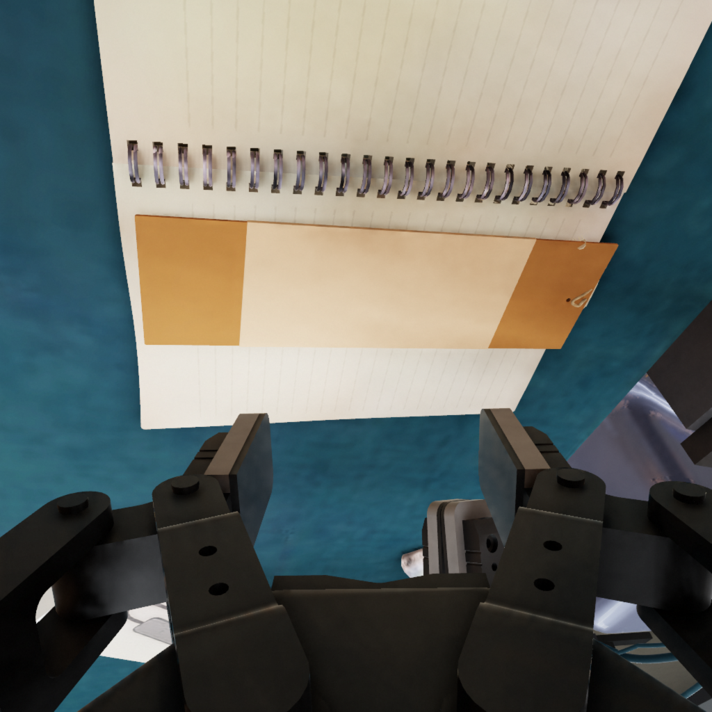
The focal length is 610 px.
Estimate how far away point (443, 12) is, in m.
0.20
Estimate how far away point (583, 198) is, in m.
0.26
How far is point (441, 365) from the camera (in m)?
0.33
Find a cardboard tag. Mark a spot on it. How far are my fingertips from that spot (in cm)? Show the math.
Where the fingertips would meet: pixel (375, 450), depth ~ 15.4 cm
Cardboard tag: pixel (397, 279), depth ~ 27.5 cm
Ahead = object depth - fingertip depth = 27.5 - 15.4 = 12.1 cm
Right of the fingertips ~ 1.4 cm
Down from the fingertips ~ -5.9 cm
Distance = sqrt(ahead**2 + right**2 + down**2) = sqrt(12.1**2 + 1.4**2 + (-5.9)**2) = 13.5 cm
